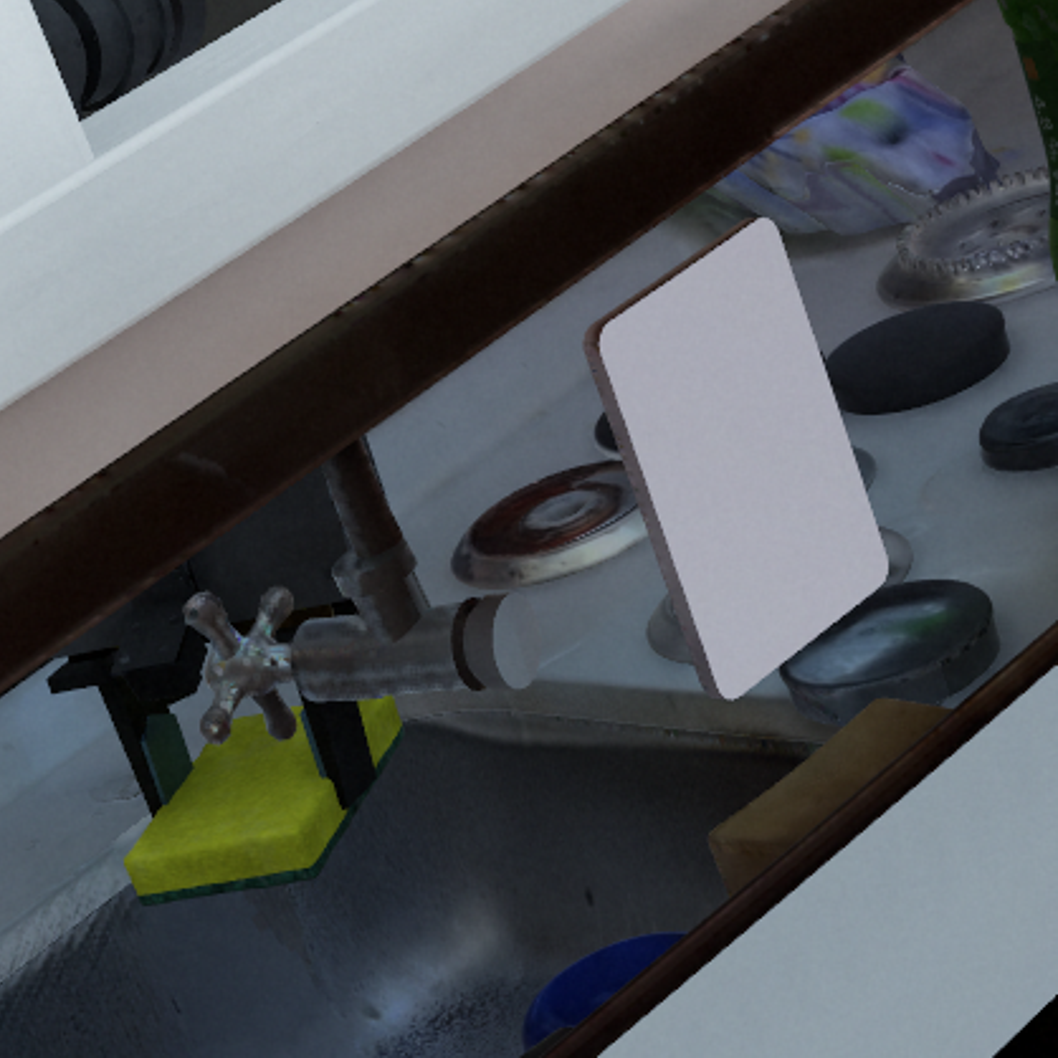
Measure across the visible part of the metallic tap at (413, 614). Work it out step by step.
Actual size ≈ 4.3 cm
Edges: (408, 544), (419, 693)
Size in pixels = √((419 − 408)² + (693 − 544)²) = 149 px
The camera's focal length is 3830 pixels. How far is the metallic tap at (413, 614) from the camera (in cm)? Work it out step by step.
Depth = focal length × actual size / size in pixels = 3830 × 4.3 / 149 = 110.5 cm
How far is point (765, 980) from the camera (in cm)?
114.3
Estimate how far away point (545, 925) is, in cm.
160.9
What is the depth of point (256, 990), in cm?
160.1
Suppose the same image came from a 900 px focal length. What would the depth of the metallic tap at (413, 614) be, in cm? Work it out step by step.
Depth = focal length × actual size / size in pixels = 900 × 4.3 / 149 = 26.0 cm
